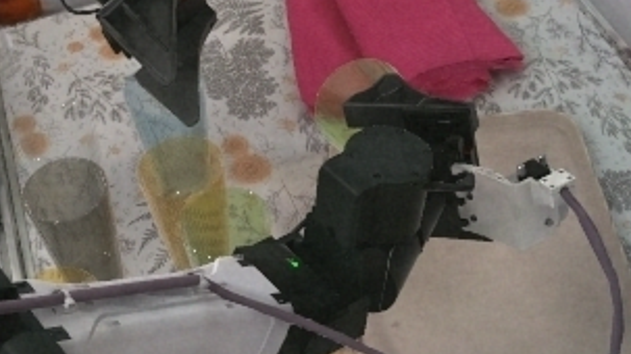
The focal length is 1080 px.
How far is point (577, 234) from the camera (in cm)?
108.3
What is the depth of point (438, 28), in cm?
126.8
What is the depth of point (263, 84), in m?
1.30
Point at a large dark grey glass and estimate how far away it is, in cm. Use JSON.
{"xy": [84, 232], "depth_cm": 102.2}
